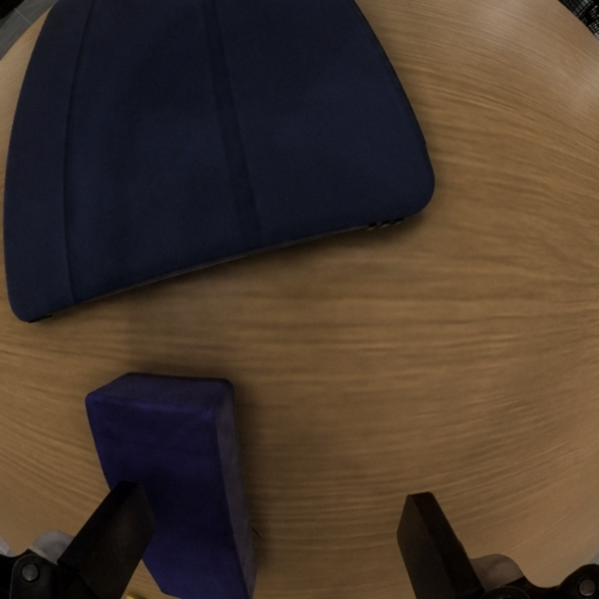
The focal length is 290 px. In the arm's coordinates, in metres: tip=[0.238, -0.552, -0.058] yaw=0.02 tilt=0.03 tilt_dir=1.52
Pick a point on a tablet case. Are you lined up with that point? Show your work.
Tablet case: at (282, 112)
Going straight down, the gripper lands at: (279, 448)
Error right in the picture ≈ 0.003 m
Error up in the picture ≈ 0.125 m
Picture right, in the arm's axes = (cos(yaw), sin(yaw)) = (cos(0.02), sin(0.02)) = (1.000, 0.020)
Picture up, in the arm's axes = (-sin(yaw), cos(yaw)) = (-0.020, 1.000)
Move = error right × picture right + error up × picture up = 0.003 × (1.000, 0.020) + 0.125 × (-0.020, 1.000) = (0.001, 0.125) m
New position = tip + move = (0.238, -0.552) + (0.001, 0.125) = (0.239, -0.427) m
Length of the move = √(0.001² + 0.125²) = 0.125 m
Lined up (within 0.02 m)? 0.125 ≥ 0.02, so no
